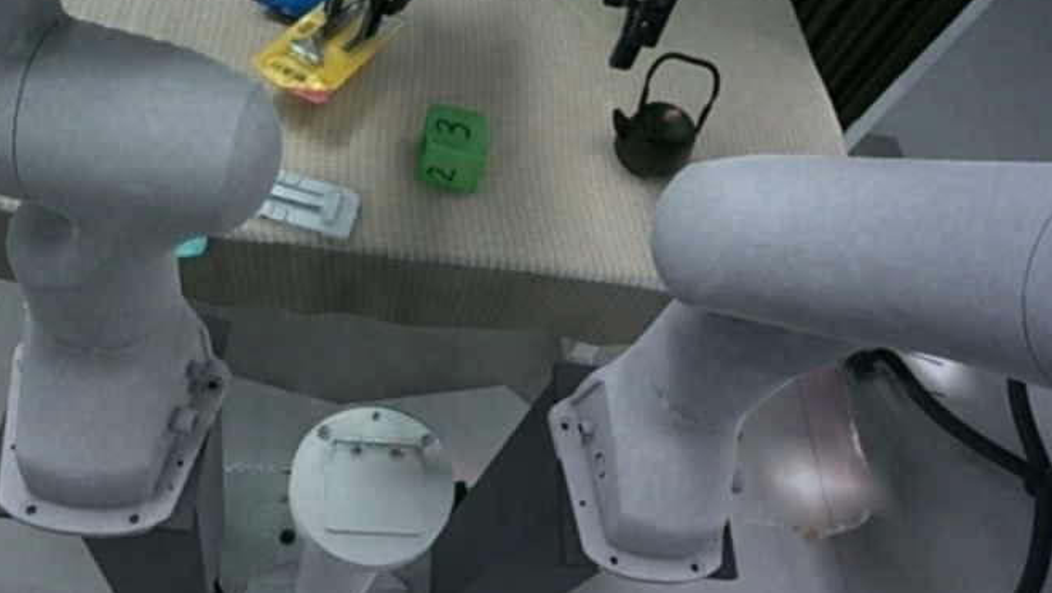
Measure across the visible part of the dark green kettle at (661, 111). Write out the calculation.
Actual span: about 15.3 cm
Edges: (633, 175), (686, 55)
Span in pixels = sqrt((686 - 633)^2 + (175 - 55)^2) = 131 px
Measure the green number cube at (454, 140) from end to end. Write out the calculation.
Actual span: about 9.1 cm
Edges: (444, 186), (462, 108)
Span in pixels = sqrt((462 - 444)^2 + (186 - 108)^2) = 80 px
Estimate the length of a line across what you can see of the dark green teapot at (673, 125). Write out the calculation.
Actual span: about 6.5 cm
Edges: (644, 111), (692, 135)
Span in pixels = sqrt((692 - 644)^2 + (135 - 111)^2) = 54 px
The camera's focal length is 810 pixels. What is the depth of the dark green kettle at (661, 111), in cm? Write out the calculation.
Depth = focal length * actual span / span in pixels = 810 * 15.3 / 131 = 94.6 cm
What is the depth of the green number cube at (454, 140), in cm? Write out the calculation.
Depth = focal length * actual span / span in pixels = 810 * 9.1 / 80 = 92.1 cm
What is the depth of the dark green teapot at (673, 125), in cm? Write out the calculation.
Depth = focal length * actual span / span in pixels = 810 * 6.5 / 54 = 97.5 cm
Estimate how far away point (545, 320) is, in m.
1.03
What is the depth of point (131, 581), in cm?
115.8
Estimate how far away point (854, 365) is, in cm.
186.9
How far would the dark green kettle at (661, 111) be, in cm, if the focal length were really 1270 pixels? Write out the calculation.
Depth = focal length * actual span / span in pixels = 1270 * 15.3 / 131 = 148.3 cm
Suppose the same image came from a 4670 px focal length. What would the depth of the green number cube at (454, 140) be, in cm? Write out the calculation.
Depth = focal length * actual span / span in pixels = 4670 * 9.1 / 80 = 531.2 cm
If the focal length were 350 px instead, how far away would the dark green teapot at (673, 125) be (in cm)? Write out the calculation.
Depth = focal length * actual span / span in pixels = 350 * 6.5 / 54 = 42.1 cm
